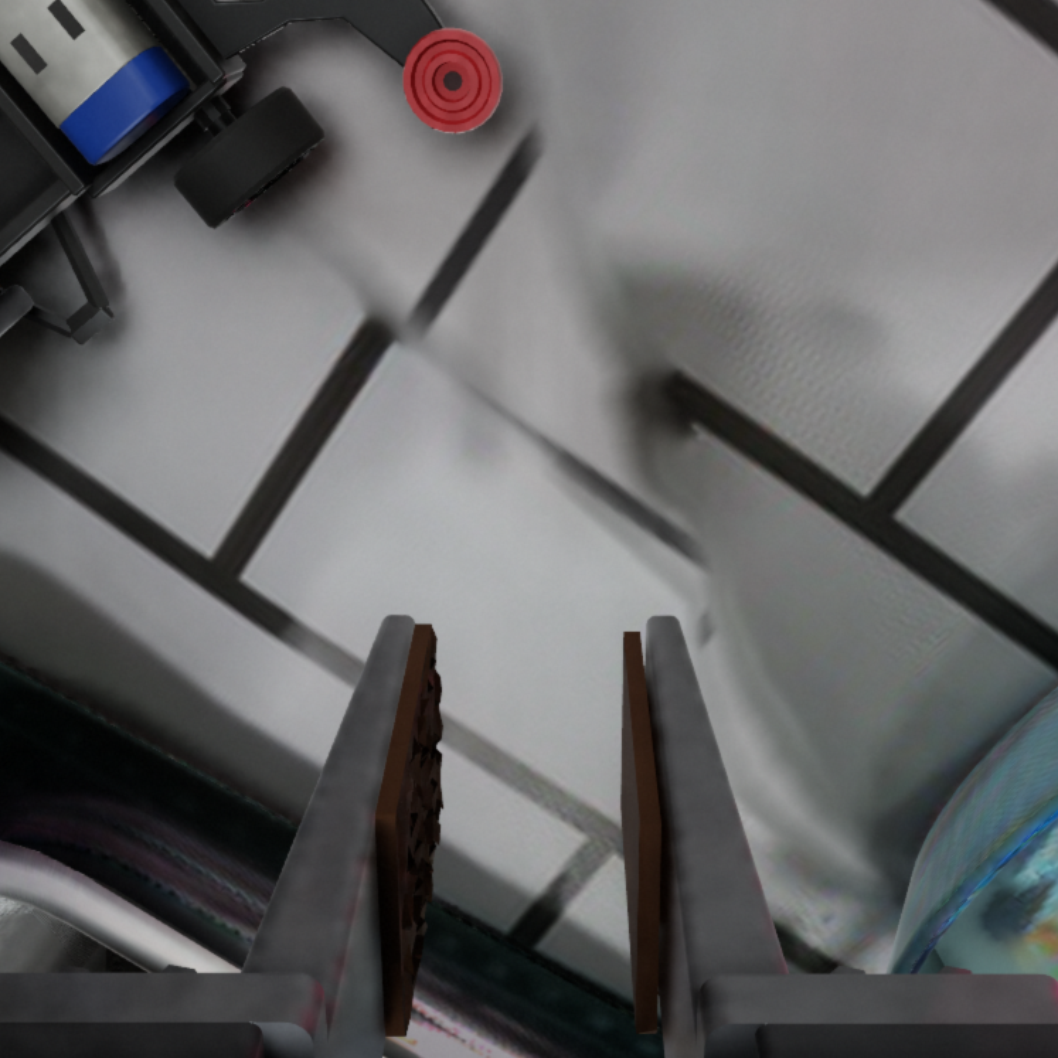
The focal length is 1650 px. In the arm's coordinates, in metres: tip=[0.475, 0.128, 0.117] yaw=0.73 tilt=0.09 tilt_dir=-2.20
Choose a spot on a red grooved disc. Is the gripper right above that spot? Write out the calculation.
Red grooved disc: pixel (455, 63)
Where the gripper would land: (573, 537)
Offset right in the image: about -0.015 m
Offset up in the image: about 0.073 m
Image right, in the arm's axes = (cos(yaw), sin(yaw)) = (cos(0.73), sin(0.73)) = (0.745, 0.667)
Image up, in the arm's axes = (-sin(yaw), cos(yaw)) = (-0.667, 0.745)
Move = offset right * image right + offset up * image up = -0.015 * (0.745, 0.667) + 0.073 * (-0.667, 0.745) = (-0.060, 0.044) m
New position = tip + move = (0.475, 0.128) + (-0.060, 0.044) = (0.415, 0.172) m
Length of the move = sqrt((-0.060)^2 + 0.044^2) = 0.074 m
Lined up (within 0.02 m)? 0.074 >= 0.02, so no
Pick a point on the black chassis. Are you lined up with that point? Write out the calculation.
Black chassis: pixel (17, 20)
Where the gripper would land: (573, 537)
Offset right in the image: about -0.072 m
Offset up in the image: about 0.077 m
Image right, in the arm's axes = (cos(yaw), sin(yaw)) = (cos(0.73), sin(0.73)) = (0.745, 0.667)
Image up, in the arm's axes = (-sin(yaw), cos(yaw)) = (-0.667, 0.745)
Move = offset right * image right + offset up * image up = -0.072 * (0.745, 0.667) + 0.077 * (-0.667, 0.745) = (-0.105, 0.009) m
New position = tip + move = (0.475, 0.128) + (-0.105, 0.009) = (0.370, 0.137) m
Length of the move = sqrt((-0.105)^2 + 0.009^2) = 0.105 m
Lined up (within 0.02 m)? 0.105 >= 0.02, so no
